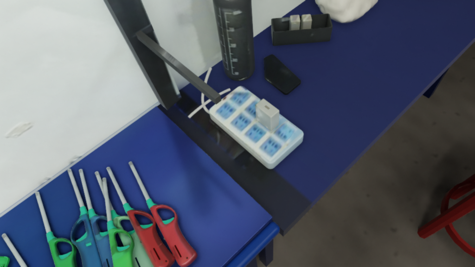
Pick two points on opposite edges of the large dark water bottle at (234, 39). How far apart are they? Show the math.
Real size: about 8.2 cm
Edge pixels: (219, 40), (253, 39)
Apparent size = sqrt((253 - 219)^2 + (40 - 39)^2) = 34 px
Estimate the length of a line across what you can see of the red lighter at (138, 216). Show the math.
Real size: about 3.6 cm
Edge pixels: (130, 221), (147, 212)
Apparent size = sqrt((147 - 130)^2 + (221 - 212)^2) = 19 px
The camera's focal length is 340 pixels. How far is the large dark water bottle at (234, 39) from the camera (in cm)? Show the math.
Distance = focal length * real size / apparent size = 340 * 8.2 / 34 = 82.0 cm
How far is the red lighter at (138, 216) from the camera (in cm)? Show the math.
Distance = focal length * real size / apparent size = 340 * 3.6 / 19 = 64.4 cm
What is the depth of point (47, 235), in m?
0.674
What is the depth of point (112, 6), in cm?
57.6
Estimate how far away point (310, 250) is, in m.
1.357
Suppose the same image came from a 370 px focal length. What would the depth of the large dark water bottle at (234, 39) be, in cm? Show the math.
Distance = focal length * real size / apparent size = 370 * 8.2 / 34 = 89.2 cm
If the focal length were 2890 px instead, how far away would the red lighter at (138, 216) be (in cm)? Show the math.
Distance = focal length * real size / apparent size = 2890 * 3.6 / 19 = 547.6 cm
